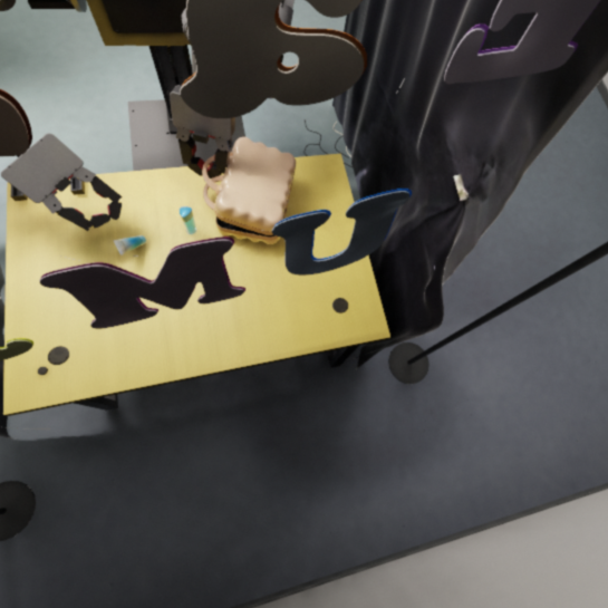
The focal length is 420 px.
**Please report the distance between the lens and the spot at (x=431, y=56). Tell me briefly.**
Roughly 1.38 m from the viewpoint.

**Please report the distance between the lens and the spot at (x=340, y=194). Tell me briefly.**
Roughly 1.63 m from the viewpoint.

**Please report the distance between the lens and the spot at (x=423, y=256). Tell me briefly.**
Roughly 1.66 m from the viewpoint.

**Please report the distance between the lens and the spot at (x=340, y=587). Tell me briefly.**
Roughly 1.74 m from the viewpoint.

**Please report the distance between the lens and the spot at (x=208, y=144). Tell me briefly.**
Roughly 2.04 m from the viewpoint.

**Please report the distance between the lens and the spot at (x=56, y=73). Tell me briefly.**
Roughly 2.58 m from the viewpoint.

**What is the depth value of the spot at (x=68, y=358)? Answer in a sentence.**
It's about 1.38 m away.

